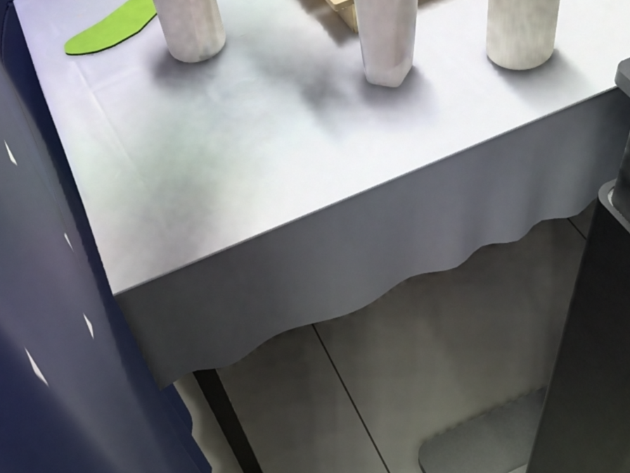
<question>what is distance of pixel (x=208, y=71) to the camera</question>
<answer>Around 39.0 in.</answer>
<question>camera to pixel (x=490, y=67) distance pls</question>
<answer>Around 36.7 in.</answer>
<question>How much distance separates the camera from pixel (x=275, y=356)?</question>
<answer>Around 61.9 in.</answer>
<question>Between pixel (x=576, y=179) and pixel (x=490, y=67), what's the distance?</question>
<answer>Around 7.2 in.</answer>
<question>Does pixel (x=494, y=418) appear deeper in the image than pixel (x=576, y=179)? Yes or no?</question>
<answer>Yes.</answer>
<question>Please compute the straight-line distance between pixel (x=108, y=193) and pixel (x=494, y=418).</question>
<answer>Around 33.2 in.</answer>
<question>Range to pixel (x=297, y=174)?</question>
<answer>Around 34.0 in.</answer>
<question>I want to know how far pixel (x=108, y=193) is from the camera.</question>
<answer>Around 34.7 in.</answer>
